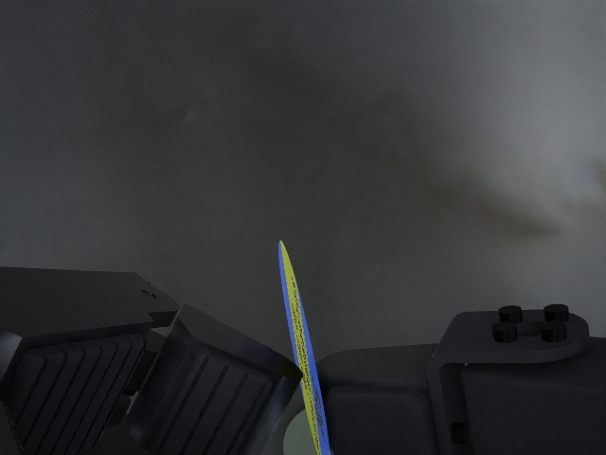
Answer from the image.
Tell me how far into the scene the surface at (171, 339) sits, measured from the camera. 0.116 m.
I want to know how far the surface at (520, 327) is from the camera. 0.104 m.
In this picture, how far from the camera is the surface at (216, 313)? 0.200 m.
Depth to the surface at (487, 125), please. 0.154 m.
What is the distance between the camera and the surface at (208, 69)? 0.170 m.
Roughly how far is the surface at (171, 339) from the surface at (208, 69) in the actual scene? 0.083 m.
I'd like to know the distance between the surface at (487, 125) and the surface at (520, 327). 0.066 m.
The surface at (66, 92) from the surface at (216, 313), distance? 0.081 m.
